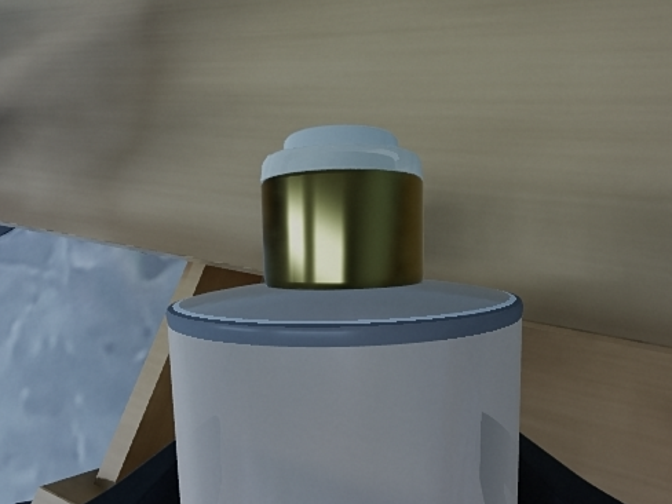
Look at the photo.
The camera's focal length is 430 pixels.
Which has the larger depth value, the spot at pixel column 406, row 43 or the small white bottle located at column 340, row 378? The spot at pixel column 406, row 43.
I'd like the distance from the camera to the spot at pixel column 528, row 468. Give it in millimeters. 72 mm.
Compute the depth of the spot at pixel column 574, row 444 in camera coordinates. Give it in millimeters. 212 mm.
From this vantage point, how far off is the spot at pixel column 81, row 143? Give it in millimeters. 266 mm.
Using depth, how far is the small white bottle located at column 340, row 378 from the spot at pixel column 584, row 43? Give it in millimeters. 187 mm.
